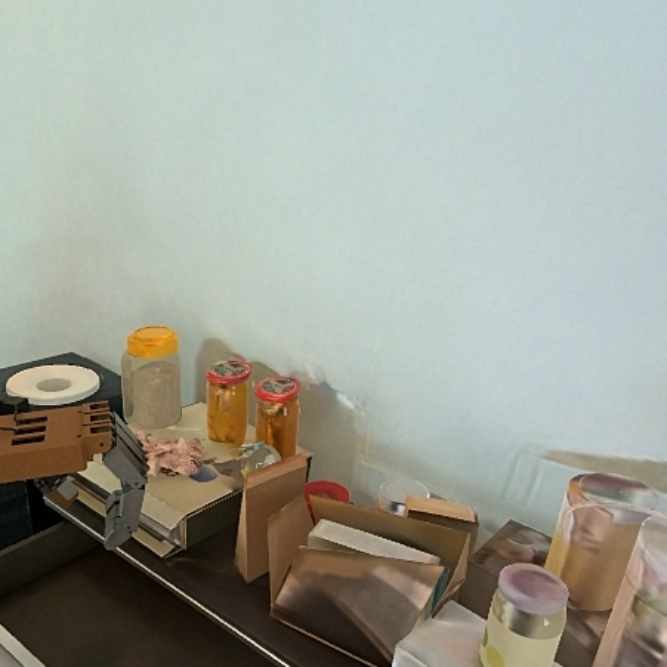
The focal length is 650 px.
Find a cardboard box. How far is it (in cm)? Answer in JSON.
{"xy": [305, 593], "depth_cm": 81.7}
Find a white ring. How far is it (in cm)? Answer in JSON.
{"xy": [39, 379], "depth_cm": 133.5}
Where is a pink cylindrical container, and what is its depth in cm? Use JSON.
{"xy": [657, 661], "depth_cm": 65.3}
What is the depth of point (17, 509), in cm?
128.7
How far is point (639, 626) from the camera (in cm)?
65.8
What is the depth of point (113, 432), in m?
0.811
